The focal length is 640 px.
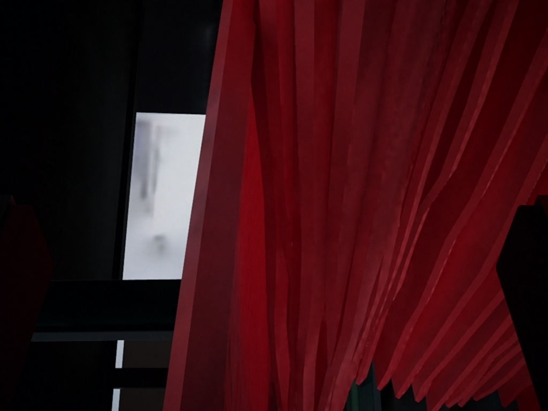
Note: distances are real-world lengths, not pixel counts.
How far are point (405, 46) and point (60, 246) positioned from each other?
867 mm

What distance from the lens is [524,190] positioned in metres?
0.155

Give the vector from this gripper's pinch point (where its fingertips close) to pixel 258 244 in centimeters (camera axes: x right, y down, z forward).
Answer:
(-0.7, 1.2, 17.8)

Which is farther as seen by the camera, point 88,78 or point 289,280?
point 88,78

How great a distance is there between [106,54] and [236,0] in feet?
3.640

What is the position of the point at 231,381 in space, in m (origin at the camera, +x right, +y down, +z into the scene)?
(-0.006, 0.027, 0.096)

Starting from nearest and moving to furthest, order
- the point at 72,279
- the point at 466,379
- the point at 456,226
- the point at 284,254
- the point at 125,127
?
the point at 284,254
the point at 456,226
the point at 466,379
the point at 72,279
the point at 125,127

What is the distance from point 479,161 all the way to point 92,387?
98.3cm

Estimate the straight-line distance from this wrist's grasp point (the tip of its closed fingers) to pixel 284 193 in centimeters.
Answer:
1.1

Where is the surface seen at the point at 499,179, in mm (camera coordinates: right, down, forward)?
(61, -7, 171)

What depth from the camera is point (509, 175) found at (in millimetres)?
163

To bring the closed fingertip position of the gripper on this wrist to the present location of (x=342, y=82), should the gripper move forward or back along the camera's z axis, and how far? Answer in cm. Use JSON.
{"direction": "back", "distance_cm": 3.1}

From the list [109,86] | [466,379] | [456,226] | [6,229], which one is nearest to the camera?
[6,229]

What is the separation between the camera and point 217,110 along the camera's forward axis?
0.064 metres

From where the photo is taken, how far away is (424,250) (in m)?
0.222

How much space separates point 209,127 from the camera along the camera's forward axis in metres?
0.063

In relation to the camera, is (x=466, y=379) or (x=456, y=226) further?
(x=466, y=379)

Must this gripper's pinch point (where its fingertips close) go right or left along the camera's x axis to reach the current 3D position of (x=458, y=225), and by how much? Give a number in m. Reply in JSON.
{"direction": "right", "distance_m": 0.052}

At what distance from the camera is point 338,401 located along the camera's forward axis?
0.687ft

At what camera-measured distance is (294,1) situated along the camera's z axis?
6.2 centimetres

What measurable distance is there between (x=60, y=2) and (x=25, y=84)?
7.33 inches

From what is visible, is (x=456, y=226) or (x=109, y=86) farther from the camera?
(x=109, y=86)

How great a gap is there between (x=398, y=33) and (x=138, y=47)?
4.393 ft

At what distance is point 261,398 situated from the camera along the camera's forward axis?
0.260m

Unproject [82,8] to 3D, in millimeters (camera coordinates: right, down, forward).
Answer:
(-295, -303, 979)

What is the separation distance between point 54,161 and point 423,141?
0.770 metres

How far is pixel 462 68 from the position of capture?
0.443 feet
